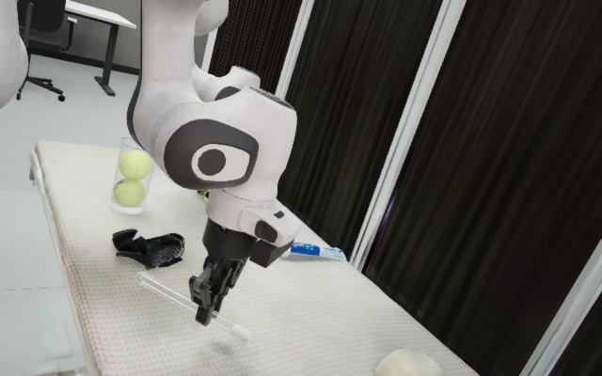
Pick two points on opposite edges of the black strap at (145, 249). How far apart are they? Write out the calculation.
Physical size ≈ 12.1 cm
Opposite edges: (114, 246), (182, 254)
Size in the image = √((182 - 114)² + (254 - 246)²) = 68 px
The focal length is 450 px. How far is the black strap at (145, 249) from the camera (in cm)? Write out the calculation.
Distance from the camera = focal length × physical size / size in the image = 450 × 12.1 / 68 = 80.1 cm
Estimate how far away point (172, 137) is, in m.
0.479
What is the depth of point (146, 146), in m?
0.535
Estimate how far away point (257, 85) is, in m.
1.093
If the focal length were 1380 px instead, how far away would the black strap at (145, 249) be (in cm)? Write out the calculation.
Distance from the camera = focal length × physical size / size in the image = 1380 × 12.1 / 68 = 245.6 cm
